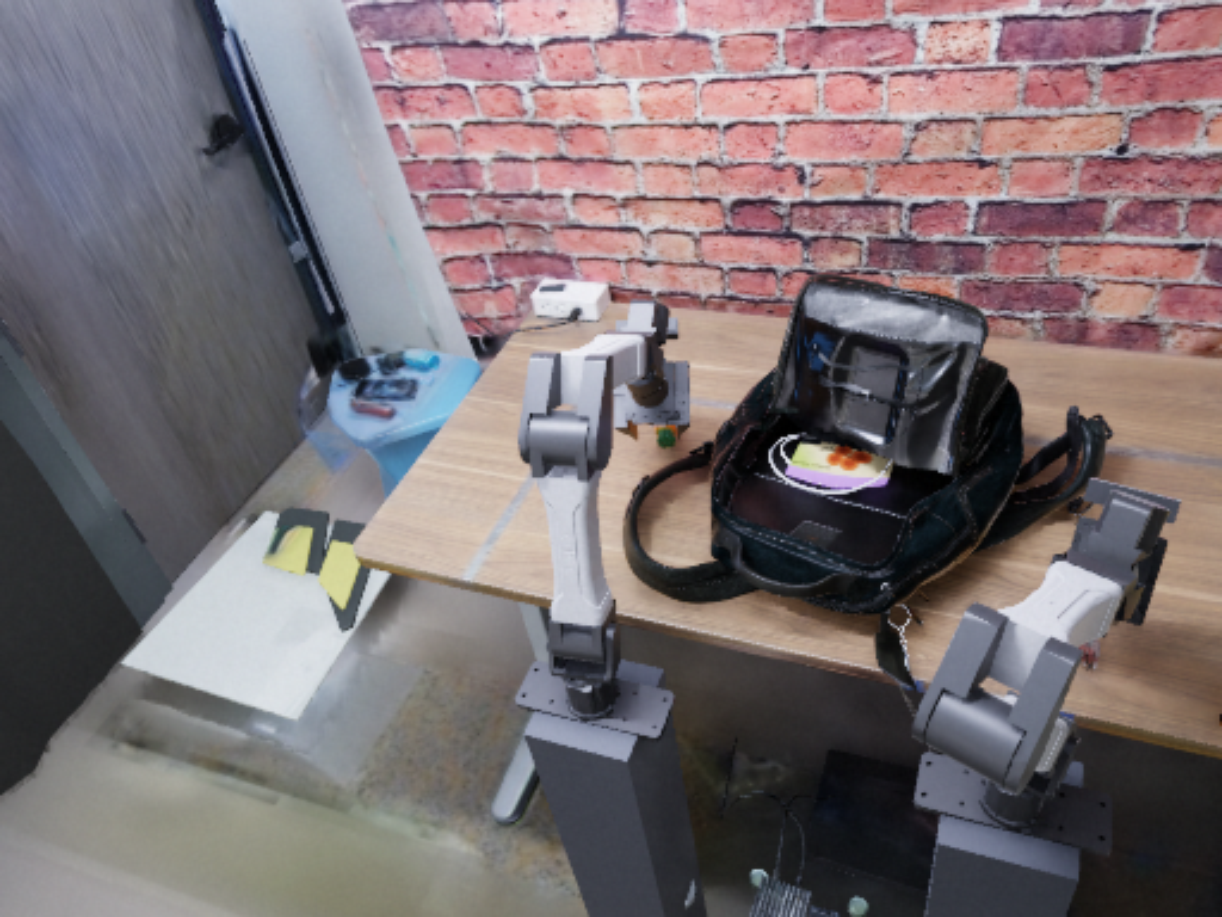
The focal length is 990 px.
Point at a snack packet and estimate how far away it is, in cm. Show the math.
Position in the image: (807, 457)
Endpoints: (794, 455), (887, 480)
Span in the image = √((887 - 794)² + (480 - 455)²) = 96 px
Physical span ≈ 13.6 cm
Distance = focal length · physical span / span in the image = 990 · 13.6 / 96 = 140.2 cm
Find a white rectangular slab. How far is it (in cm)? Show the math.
Position in the image: (268, 624)
Endpoints: (210, 692), (324, 511)
Span in the image = √((324 - 210)² + (692 - 511)²) = 214 px
Physical span ≈ 56.2 cm
Distance = focal length · physical span / span in the image = 990 · 56.2 / 214 = 260.0 cm
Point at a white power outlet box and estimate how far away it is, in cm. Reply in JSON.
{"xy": [585, 297], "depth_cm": 189.9}
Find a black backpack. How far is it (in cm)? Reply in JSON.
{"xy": [877, 395], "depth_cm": 133.3}
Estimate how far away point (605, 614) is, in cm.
117.2
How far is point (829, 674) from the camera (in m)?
2.267
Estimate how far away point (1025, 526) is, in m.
1.360
